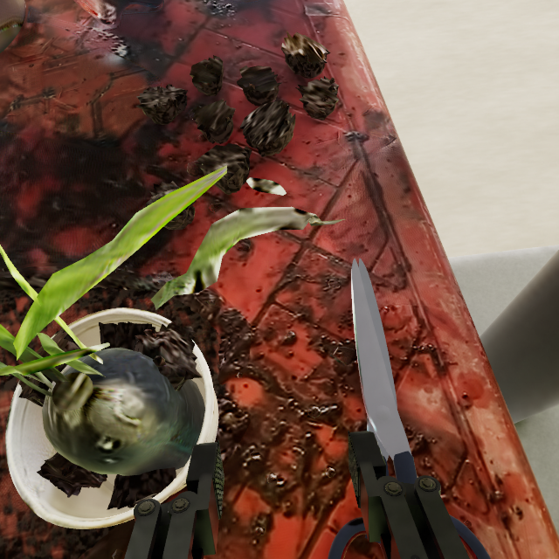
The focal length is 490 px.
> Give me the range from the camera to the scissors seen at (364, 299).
Approximately 309 millimetres.
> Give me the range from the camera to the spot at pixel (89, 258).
Approximately 152 millimetres.
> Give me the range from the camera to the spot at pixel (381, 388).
Approximately 283 millimetres.
